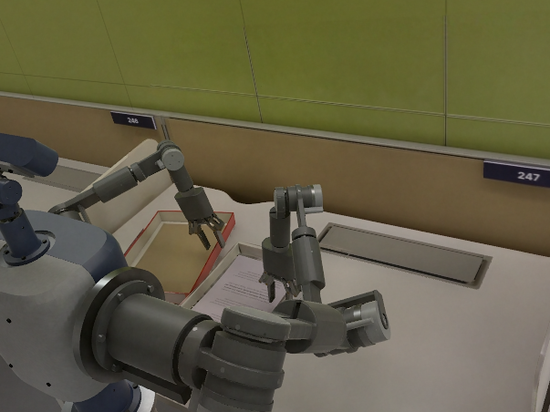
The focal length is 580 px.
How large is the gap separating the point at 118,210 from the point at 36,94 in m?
0.84

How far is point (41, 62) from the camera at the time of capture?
7.699 feet

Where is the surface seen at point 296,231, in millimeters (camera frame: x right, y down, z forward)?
(46, 53, 1225)

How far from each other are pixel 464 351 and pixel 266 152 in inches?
35.26

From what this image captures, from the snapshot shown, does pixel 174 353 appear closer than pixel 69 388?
Yes

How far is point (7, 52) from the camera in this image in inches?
95.68

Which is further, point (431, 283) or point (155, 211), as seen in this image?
point (155, 211)

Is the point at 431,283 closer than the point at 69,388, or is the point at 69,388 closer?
the point at 69,388

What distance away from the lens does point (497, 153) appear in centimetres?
152.8

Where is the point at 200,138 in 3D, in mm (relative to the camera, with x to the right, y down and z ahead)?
(-263, -239, 2050)

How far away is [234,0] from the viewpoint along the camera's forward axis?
169.2 cm

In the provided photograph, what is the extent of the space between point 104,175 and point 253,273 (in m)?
0.65

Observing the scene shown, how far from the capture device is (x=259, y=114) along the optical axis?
1891 millimetres

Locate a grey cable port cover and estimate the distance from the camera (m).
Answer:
(475, 282), 1.518 m

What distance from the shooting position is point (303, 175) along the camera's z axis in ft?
6.20

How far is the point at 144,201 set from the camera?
210.7 cm

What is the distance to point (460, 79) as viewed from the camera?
146.8cm

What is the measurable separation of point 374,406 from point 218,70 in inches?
44.78
